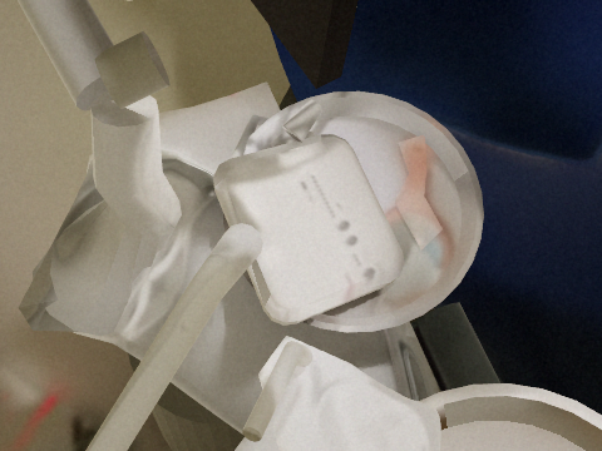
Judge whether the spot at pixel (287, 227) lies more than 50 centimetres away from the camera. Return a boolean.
true

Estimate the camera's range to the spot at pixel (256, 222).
Around 111.6 centimetres.

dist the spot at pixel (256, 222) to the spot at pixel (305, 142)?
Just about 9.5 centimetres.

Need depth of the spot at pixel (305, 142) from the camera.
Estimated at 116.2 centimetres.

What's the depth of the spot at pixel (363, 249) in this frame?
Around 112.0 centimetres.

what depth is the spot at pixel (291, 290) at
109.4 centimetres.

